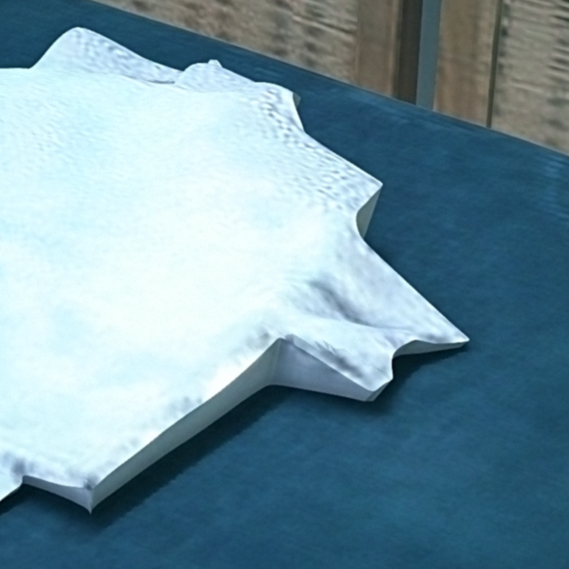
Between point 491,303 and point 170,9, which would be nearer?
point 491,303

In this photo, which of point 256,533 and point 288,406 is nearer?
point 256,533

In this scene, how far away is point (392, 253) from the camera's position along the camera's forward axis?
1116 millimetres

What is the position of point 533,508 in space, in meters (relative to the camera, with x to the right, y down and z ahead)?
(0.087, 0.079, 0.967)

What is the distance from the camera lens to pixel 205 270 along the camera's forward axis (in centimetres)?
102.7

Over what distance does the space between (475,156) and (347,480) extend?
0.253 m

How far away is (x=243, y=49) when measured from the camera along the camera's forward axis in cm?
127.8

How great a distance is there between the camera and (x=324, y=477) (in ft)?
3.212

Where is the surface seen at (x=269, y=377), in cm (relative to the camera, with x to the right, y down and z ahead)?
(-0.6, 3.5, 102.5)

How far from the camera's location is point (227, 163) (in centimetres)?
107.2

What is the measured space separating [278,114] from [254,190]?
0.062 meters

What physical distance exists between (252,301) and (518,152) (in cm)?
22.5

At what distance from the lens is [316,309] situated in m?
1.024

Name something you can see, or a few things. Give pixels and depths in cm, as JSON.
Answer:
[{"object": "white cloth", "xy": [171, 317], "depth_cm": 100.2}]

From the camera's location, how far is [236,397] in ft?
3.312

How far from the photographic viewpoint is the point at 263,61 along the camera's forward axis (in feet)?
4.149

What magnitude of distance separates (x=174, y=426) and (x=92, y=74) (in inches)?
9.03

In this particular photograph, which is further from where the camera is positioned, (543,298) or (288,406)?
(543,298)
